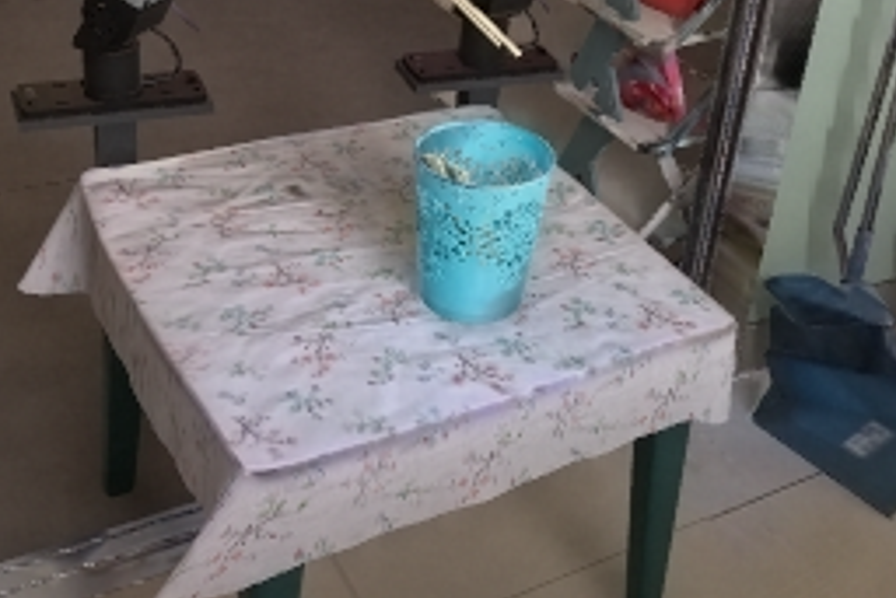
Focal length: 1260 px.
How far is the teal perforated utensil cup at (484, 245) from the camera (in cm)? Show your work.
Actual size ≈ 19.2 cm
Edges: (484, 119), (484, 321)
Apparent size = 321 − 119 = 202 px
Depth = focal length × actual size ÷ apparent size = 1260 × 19.2 ÷ 202 = 119.8 cm
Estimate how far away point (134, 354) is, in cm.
115.9
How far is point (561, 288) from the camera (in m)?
1.240
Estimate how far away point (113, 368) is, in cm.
138.4
